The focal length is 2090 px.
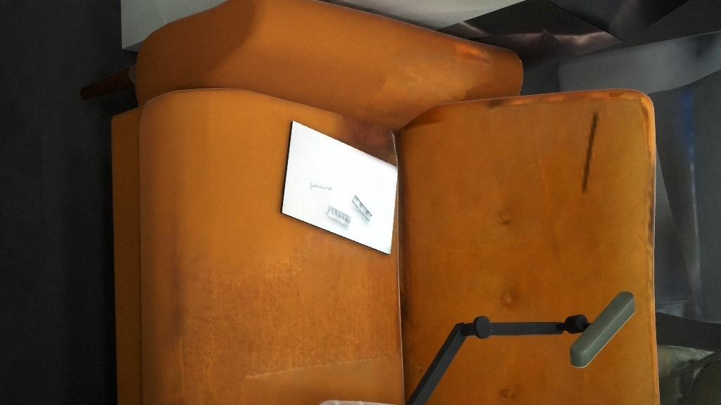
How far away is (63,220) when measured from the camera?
4229mm

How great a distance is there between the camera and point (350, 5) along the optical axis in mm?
4182

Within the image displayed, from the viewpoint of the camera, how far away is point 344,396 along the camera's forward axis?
4.07 metres

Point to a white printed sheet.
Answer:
[376,190]

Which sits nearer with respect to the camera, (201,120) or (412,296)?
(201,120)

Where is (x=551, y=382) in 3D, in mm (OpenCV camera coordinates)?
(373, 351, 4084)

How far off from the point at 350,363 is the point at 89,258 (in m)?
0.59

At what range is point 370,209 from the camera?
420.4 cm

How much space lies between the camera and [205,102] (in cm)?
397.5

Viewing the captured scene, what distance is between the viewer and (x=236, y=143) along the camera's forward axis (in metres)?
3.99

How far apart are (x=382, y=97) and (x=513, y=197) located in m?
0.33

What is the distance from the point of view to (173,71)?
160.93 inches

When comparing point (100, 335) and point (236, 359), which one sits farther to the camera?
point (100, 335)

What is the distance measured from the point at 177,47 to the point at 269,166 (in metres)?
0.30

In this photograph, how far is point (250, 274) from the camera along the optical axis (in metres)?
3.96

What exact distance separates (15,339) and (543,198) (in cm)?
108.0

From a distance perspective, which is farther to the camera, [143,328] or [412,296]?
[412,296]

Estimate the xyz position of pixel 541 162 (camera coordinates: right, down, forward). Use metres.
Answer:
(0.362, -0.081, 4.189)
